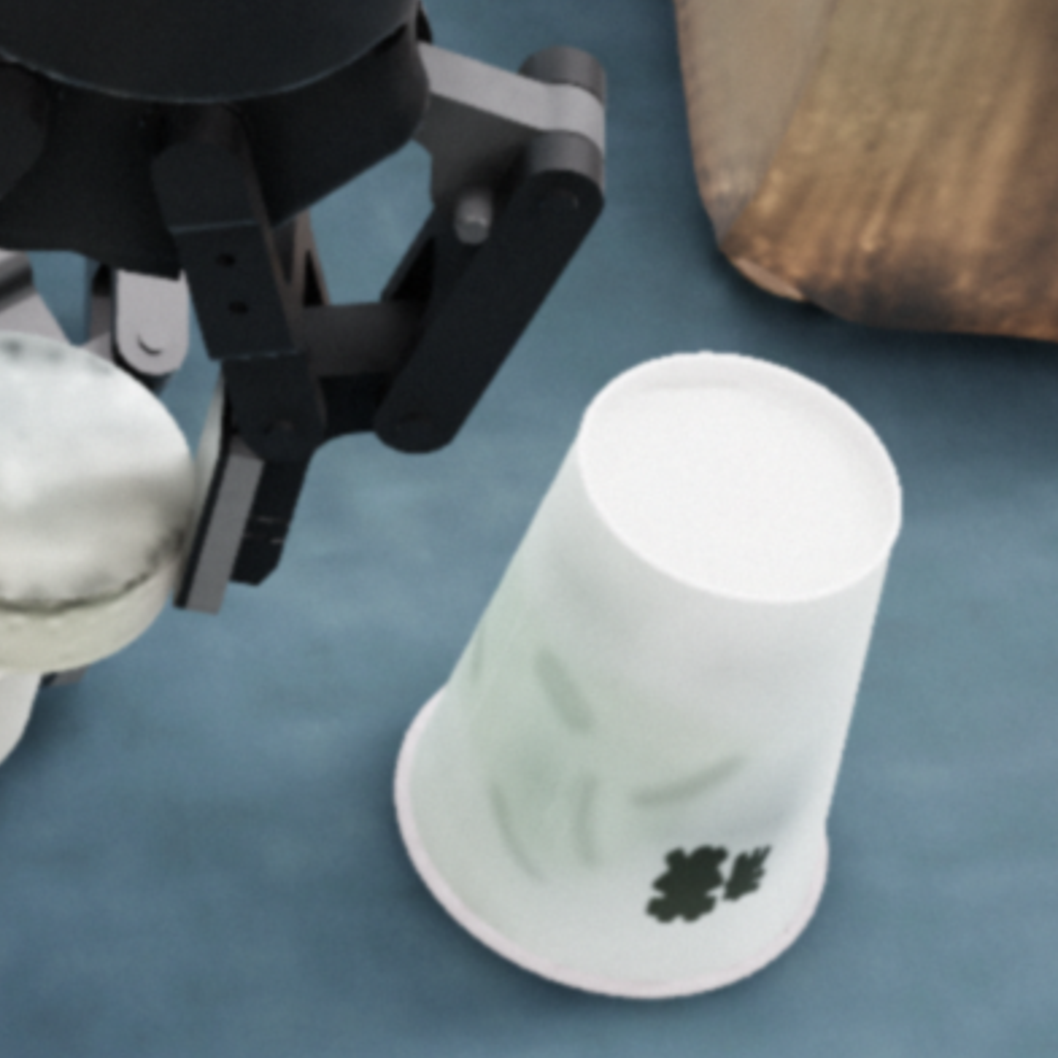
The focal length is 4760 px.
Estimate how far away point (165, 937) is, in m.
0.764
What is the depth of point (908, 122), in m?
0.839
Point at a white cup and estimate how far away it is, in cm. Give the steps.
Position in the image: (692, 767)
Endpoints: (575, 987), (710, 353)
Apparent size = sqrt((710 - 575)^2 + (987 - 353)^2) = 648 px
True size: about 10.5 cm
Depth = focal length * true size / apparent size = 4760 * 10.5 / 648 = 77.1 cm
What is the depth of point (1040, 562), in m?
0.852
